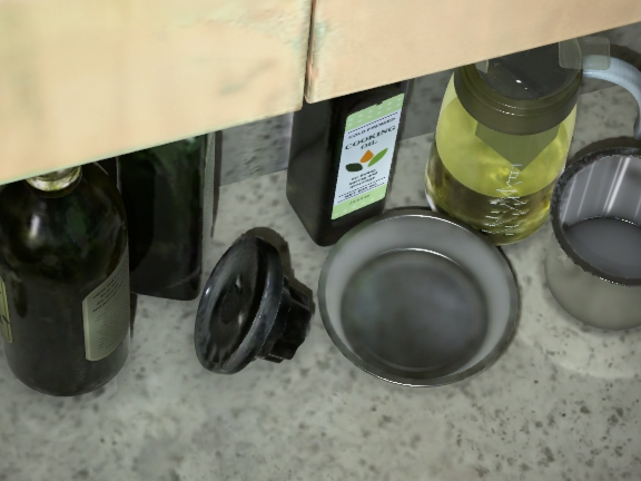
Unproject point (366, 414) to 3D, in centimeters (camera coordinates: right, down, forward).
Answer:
(3.0, 11.4, 152.6)

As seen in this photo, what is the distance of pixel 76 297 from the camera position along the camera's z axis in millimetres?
1394

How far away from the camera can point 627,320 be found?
155.1 centimetres

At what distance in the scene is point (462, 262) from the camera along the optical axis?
158.1cm

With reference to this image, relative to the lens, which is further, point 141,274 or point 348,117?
point 141,274

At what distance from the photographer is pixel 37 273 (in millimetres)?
1368

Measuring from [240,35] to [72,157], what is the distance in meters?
0.089

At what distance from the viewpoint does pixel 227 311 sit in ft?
4.969

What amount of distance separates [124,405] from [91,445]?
35mm

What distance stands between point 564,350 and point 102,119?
2.332 feet

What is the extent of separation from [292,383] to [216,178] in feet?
0.519

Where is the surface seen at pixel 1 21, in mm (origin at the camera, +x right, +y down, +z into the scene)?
(-113, -78, 826)

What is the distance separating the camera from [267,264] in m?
1.480

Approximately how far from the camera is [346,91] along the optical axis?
94.9 cm

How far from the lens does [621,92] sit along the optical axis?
65.41 inches

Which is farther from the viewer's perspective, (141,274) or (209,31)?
(141,274)

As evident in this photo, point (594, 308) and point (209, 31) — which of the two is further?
point (594, 308)
